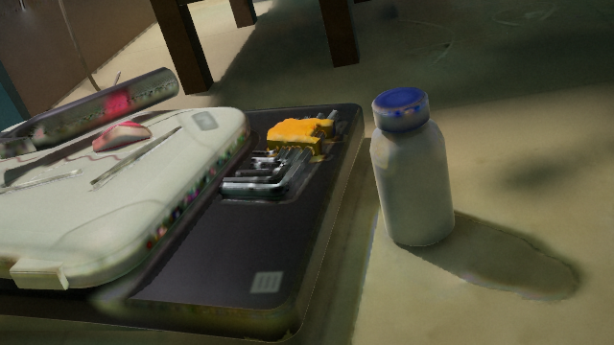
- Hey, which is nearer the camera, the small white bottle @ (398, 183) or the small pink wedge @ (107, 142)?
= small white bottle
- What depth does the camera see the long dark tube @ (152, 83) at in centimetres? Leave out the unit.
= 44
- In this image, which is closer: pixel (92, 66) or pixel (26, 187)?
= pixel (26, 187)
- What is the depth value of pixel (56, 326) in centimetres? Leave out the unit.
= 34
